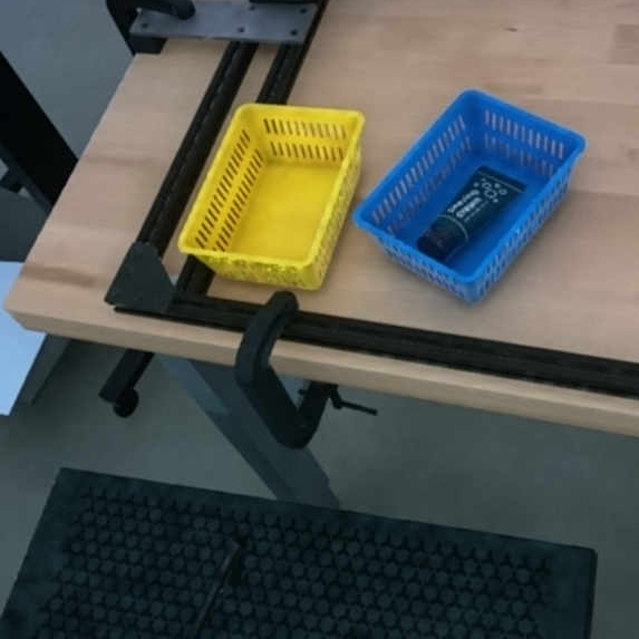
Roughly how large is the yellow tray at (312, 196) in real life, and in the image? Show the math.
Physical size ≈ 15.3 cm
Edge pixels: (243, 279), (304, 107)
Apparent size = √((304 − 243)² + (279 − 107)²) = 182 px
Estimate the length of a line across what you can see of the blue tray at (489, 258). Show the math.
Physical size ≈ 15.3 cm
Edge pixels: (407, 267), (532, 113)
Apparent size = √((532 − 407)² + (267 − 113)²) = 198 px
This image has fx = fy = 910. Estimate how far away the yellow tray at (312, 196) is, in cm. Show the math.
Distance from the camera = focal length × physical size / apparent size = 910 × 15.3 / 182 = 76.5 cm
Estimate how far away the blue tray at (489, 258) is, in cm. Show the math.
Distance from the camera = focal length × physical size / apparent size = 910 × 15.3 / 198 = 70.3 cm
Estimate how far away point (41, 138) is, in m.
1.264
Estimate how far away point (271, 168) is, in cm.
80.2
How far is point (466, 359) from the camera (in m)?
0.649
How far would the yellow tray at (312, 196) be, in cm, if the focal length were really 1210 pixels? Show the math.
Distance from the camera = focal length × physical size / apparent size = 1210 × 15.3 / 182 = 101.7 cm
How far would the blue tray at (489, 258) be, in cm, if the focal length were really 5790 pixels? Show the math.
Distance from the camera = focal length × physical size / apparent size = 5790 × 15.3 / 198 = 447.4 cm
